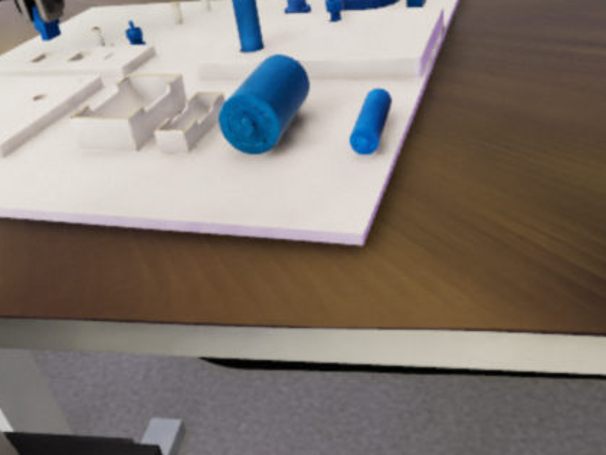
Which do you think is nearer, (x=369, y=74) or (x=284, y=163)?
(x=284, y=163)

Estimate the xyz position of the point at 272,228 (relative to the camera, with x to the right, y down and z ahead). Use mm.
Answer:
(-13, 0, 262)

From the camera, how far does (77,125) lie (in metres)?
0.344

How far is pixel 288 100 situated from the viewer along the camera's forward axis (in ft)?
1.055

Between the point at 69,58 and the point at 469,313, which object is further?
the point at 69,58

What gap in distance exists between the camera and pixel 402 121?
0.333 meters

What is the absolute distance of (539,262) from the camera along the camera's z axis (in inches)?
9.12

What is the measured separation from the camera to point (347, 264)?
0.245m

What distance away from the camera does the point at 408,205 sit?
276mm

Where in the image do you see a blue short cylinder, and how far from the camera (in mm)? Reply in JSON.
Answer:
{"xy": [248, 19], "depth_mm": 410}

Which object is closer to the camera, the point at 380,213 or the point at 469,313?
the point at 469,313

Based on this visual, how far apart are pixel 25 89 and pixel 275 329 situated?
30.3 cm

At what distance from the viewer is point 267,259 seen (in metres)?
0.254

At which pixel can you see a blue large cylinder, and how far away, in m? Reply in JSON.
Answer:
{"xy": [239, 118], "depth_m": 0.313}

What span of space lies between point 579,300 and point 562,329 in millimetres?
17

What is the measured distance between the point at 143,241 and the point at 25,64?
287 millimetres

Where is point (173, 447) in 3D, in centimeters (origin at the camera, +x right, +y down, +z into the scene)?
(-25.1, 42.6, 117.1)

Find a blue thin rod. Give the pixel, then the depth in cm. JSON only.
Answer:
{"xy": [359, 138], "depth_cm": 30.2}

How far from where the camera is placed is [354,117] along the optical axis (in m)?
0.345

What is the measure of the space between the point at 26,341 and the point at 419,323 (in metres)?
0.167
